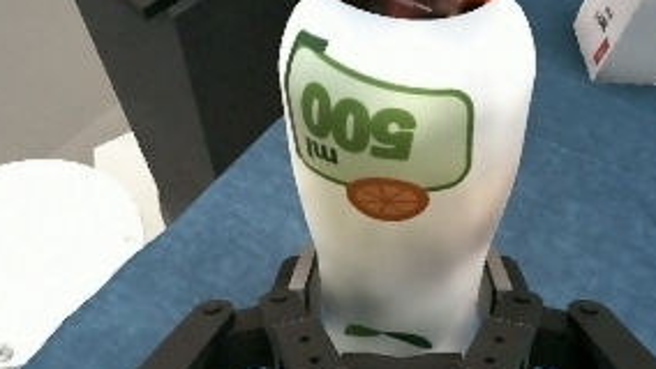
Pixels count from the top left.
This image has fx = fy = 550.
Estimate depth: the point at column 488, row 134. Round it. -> 12 cm
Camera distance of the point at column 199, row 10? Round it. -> 43 cm
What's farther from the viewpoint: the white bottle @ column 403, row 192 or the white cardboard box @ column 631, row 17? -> the white cardboard box
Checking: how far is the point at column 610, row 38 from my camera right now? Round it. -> 37 cm
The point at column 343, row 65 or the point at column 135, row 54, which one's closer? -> the point at column 343, row 65
